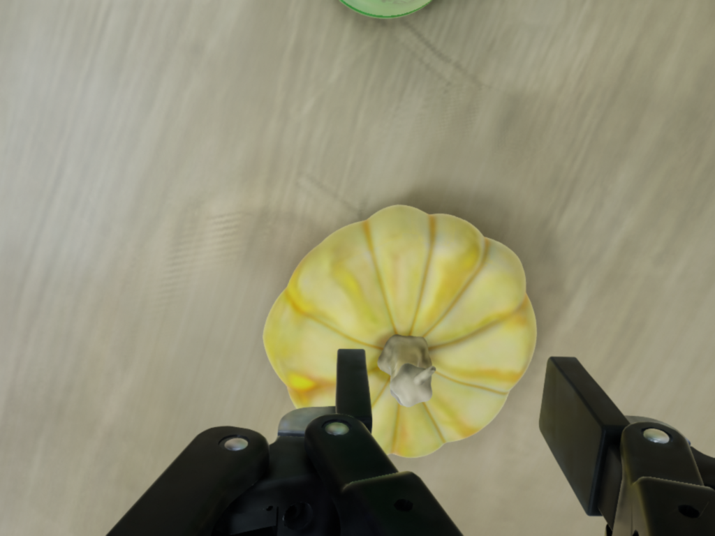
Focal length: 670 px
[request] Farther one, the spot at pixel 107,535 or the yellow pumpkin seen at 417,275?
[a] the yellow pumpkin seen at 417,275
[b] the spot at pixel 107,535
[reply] a
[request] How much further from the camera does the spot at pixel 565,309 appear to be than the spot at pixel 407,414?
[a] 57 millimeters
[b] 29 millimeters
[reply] a
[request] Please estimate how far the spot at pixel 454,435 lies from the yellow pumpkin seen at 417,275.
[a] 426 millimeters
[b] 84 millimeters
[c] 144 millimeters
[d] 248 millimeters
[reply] b
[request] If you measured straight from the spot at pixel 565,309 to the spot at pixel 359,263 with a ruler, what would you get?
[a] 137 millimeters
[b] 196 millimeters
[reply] a
